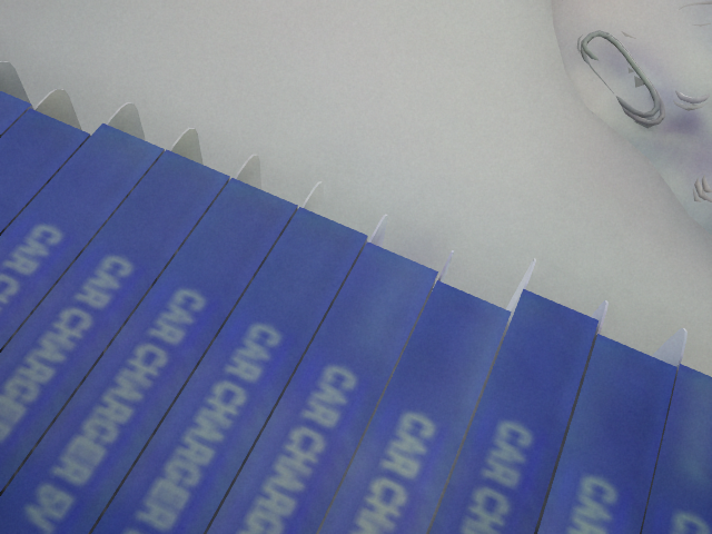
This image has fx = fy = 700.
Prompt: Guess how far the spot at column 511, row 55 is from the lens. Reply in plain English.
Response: Along the camera's viewing axis, the spot at column 511, row 55 is 38.7cm out.

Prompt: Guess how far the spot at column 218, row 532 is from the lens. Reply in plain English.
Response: Along the camera's viewing axis, the spot at column 218, row 532 is 16.9cm out.

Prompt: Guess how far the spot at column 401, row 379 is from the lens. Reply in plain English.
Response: Along the camera's viewing axis, the spot at column 401, row 379 is 19.3cm out.

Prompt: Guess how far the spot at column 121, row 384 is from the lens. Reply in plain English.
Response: Along the camera's viewing axis, the spot at column 121, row 384 is 18.6cm out.

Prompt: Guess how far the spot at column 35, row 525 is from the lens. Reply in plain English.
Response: Along the camera's viewing axis, the spot at column 35, row 525 is 16.7cm out.

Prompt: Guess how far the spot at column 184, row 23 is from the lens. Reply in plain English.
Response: Along the camera's viewing axis, the spot at column 184, row 23 is 38.1cm out.

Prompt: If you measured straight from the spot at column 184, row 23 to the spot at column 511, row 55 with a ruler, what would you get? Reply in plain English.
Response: Measured in 3D, the distance from the spot at column 184, row 23 to the spot at column 511, row 55 is 18.0cm.

